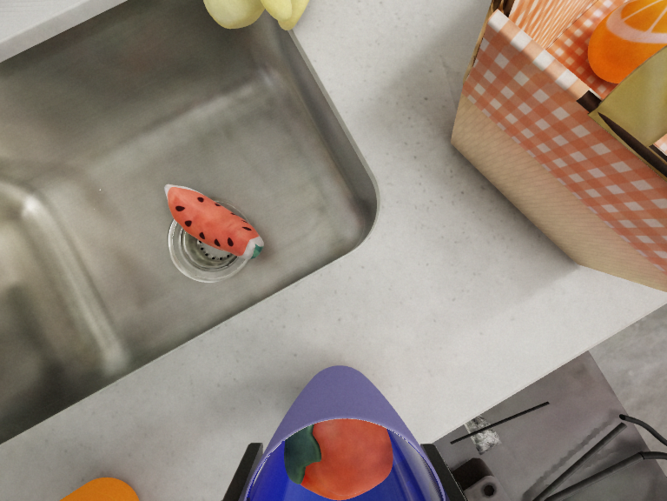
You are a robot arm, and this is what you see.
* **the watermelon slice toy located at (184, 199) camera depth (cm):** 28
* **the point at (314, 309) camera depth (cm):** 17
* **the point at (164, 323) camera depth (cm):** 32
* **the point at (226, 268) camera depth (cm):** 33
* **the point at (624, 177) camera depth (cm):** 10
* **the point at (289, 386) camera depth (cm):** 17
* **lens-to-point at (65, 319) distance (cm):** 29
* **measured depth of the point at (272, 42) (cm):** 27
